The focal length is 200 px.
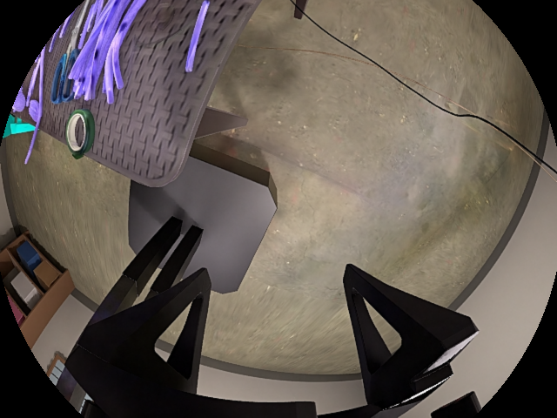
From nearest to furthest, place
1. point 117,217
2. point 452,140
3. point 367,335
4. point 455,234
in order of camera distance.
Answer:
point 367,335 < point 452,140 < point 117,217 < point 455,234

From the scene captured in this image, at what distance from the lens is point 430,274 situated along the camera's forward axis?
4.057 feet

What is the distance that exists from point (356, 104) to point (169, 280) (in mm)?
999

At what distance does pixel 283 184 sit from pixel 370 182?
44.8 centimetres

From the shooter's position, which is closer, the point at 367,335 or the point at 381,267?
the point at 367,335

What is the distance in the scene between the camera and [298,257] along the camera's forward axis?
3.644ft

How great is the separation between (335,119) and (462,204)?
44.95 inches

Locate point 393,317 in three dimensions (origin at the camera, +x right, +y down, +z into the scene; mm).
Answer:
(41, 39, 55)

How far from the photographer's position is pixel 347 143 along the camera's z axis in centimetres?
84.7

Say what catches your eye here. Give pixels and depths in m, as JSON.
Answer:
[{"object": "green tape roll", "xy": [77, 153], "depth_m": 0.147}]

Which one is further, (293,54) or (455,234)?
(455,234)

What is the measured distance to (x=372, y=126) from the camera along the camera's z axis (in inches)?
31.90

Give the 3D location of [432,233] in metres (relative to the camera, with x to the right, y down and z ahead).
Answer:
(1.066, 0.172, 1.066)

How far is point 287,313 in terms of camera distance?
1339 millimetres

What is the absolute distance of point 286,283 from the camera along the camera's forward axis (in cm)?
120.0

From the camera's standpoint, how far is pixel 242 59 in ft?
2.230

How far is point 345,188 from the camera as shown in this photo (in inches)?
37.03

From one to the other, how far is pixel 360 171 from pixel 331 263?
0.570 metres
